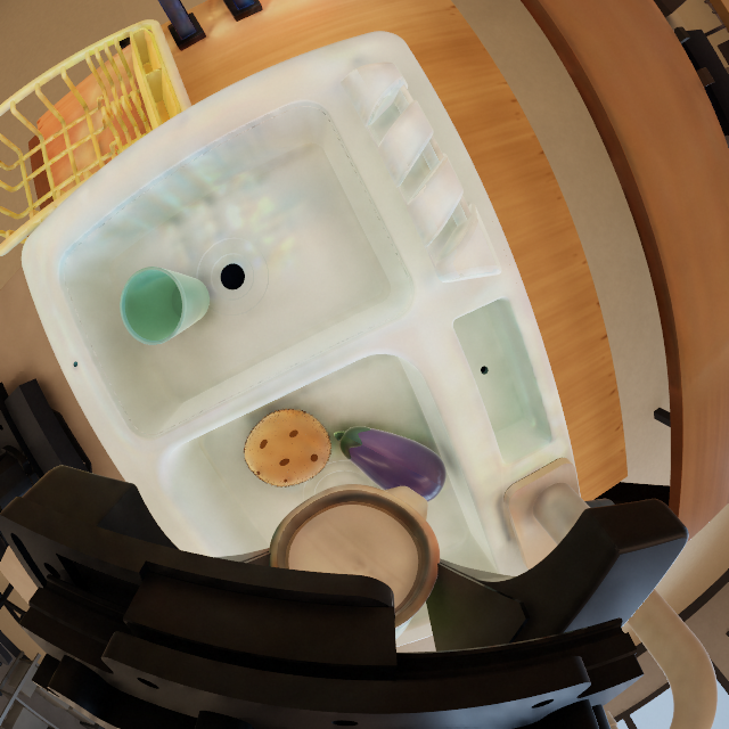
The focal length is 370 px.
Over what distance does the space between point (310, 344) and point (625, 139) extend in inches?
8.88

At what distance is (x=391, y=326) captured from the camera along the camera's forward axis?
0.175 meters

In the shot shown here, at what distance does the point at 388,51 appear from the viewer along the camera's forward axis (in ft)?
0.462

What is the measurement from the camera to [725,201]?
0.506 ft

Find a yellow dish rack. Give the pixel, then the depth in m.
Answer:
(148,67), 0.192 m

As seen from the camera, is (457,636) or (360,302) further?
(360,302)

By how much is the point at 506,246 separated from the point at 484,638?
167 millimetres

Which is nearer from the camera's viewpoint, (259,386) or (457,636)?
(457,636)

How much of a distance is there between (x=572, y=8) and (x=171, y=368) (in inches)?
14.16

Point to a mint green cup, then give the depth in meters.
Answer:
(155, 294), 0.193 meters

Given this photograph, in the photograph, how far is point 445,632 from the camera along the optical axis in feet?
0.327

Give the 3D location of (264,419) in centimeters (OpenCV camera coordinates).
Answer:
(-6.3, 3.5, 22.3)

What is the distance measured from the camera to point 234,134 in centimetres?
15.0

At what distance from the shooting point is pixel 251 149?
0.566 feet

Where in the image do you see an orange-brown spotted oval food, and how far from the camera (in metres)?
[304, 450], 0.214 metres

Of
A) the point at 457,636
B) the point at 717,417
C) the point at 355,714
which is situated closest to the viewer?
the point at 355,714

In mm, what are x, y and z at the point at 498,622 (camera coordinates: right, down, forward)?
(31, 61, 67)

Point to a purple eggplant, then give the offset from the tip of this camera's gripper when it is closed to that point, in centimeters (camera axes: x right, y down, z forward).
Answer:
[395, 469], offset (2.6, -2.1, 7.4)

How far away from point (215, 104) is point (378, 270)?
0.449 feet

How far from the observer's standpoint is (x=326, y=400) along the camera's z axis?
0.796 ft

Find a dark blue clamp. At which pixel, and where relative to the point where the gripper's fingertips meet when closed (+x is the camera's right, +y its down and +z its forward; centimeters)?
[185,32], offset (-13.6, -34.9, 3.5)

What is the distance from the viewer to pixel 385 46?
140mm
